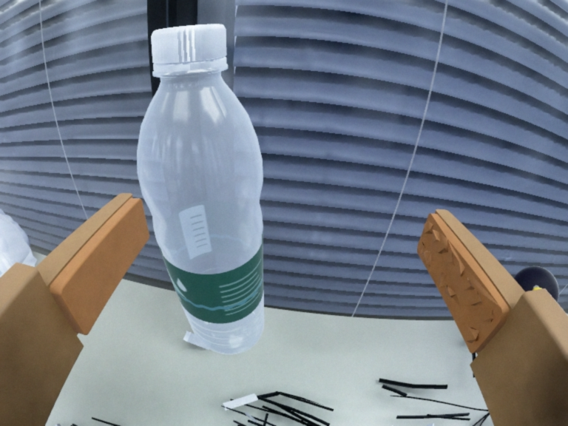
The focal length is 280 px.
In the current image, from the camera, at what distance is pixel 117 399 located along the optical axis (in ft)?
0.524

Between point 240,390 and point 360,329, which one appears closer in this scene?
point 240,390

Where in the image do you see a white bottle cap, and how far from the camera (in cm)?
(176, 51), 8.5 cm

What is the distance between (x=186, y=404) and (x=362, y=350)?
153mm

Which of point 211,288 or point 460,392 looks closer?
point 211,288

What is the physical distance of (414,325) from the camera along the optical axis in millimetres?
237

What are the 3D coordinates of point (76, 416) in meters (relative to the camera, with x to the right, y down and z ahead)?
(-0.167, 0.164, 0.136)

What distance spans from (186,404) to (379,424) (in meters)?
0.148

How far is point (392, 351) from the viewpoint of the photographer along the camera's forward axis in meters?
0.216

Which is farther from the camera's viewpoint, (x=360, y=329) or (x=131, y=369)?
(x=360, y=329)

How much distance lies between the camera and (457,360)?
202 millimetres

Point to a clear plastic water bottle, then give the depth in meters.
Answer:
(214, 246), 0.126 meters

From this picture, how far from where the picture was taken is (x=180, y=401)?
0.557 feet

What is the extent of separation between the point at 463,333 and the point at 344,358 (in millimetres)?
195

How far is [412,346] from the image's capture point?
0.718 ft

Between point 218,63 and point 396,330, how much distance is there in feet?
0.837

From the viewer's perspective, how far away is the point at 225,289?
5.76 inches

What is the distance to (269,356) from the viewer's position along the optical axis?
21.1 centimetres

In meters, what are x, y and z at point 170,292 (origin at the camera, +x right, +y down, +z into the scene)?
(-0.113, 0.079, 0.254)
